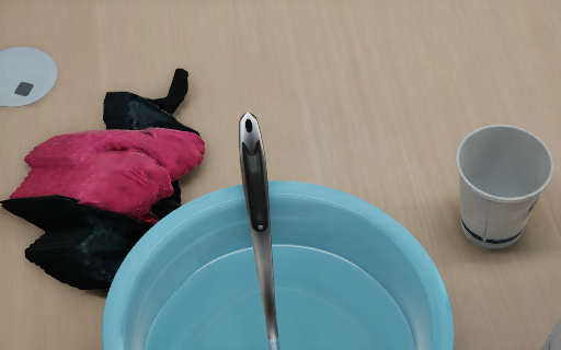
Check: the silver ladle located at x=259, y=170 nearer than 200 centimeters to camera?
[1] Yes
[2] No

1

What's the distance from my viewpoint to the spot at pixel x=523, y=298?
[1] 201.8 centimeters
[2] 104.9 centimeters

2

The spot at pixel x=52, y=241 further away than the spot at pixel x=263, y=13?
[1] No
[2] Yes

1

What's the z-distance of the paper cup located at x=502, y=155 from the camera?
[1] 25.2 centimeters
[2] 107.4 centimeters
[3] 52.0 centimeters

2

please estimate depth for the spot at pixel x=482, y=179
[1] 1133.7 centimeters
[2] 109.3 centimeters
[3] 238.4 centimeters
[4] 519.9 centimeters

2

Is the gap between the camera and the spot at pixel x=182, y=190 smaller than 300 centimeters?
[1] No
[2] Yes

2

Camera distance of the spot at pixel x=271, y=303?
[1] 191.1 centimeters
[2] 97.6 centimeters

2

